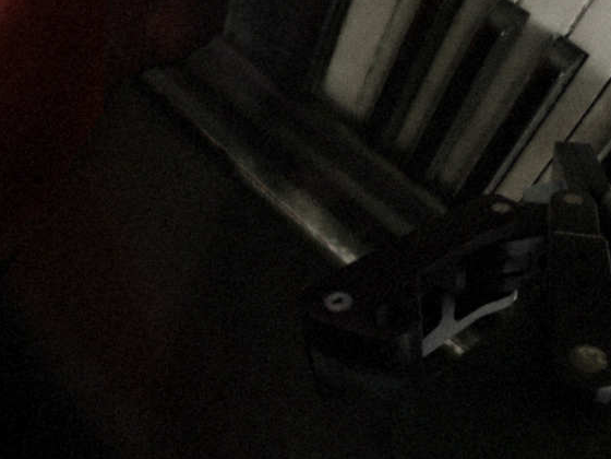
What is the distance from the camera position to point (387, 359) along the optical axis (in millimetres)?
86

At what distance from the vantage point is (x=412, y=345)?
3.39 inches

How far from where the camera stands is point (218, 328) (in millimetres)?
218

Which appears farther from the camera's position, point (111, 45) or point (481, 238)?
point (111, 45)

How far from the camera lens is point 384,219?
0.759 ft

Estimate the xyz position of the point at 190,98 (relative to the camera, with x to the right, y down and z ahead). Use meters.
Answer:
(-0.059, -0.063, 0.250)

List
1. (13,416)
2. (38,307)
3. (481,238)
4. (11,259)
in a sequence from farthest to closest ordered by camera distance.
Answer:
(11,259) > (38,307) > (13,416) > (481,238)

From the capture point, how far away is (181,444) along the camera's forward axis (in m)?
0.221

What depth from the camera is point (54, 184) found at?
548 mm

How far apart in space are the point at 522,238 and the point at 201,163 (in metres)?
0.154

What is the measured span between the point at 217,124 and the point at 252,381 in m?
0.118

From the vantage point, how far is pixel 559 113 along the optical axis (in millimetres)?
183

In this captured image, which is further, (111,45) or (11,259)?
(11,259)

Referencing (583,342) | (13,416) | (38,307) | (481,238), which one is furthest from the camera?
(38,307)

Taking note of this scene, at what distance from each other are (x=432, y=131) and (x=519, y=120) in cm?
4.2

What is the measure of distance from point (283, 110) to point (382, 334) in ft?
0.622

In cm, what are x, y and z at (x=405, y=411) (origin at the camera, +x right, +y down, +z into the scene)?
(1.4, 2.8, 7.5)

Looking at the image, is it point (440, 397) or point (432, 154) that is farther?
point (432, 154)

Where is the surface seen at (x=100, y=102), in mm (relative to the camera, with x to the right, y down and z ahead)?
(-228, -130, 527)

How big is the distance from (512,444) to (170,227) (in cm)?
18.9

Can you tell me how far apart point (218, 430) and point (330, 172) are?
0.127 meters

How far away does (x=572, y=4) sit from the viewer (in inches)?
6.17

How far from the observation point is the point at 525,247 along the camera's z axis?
0.111m
